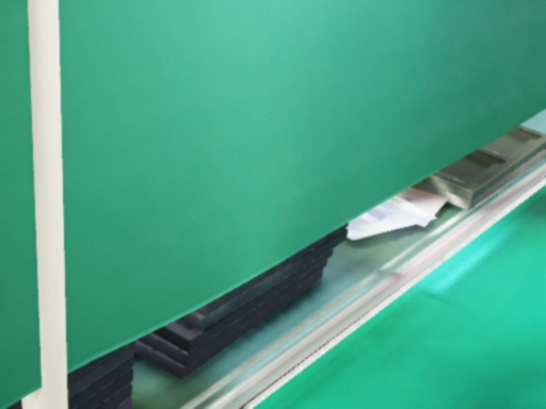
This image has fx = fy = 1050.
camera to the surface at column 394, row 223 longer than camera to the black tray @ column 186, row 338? yep
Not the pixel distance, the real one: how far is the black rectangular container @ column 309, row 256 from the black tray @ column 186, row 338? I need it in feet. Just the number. 1
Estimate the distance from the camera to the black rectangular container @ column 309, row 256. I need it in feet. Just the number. 6
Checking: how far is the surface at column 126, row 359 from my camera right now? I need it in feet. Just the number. 5
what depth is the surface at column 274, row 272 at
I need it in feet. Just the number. 6
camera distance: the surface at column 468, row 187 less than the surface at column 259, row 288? nope
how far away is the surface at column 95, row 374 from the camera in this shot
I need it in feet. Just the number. 5
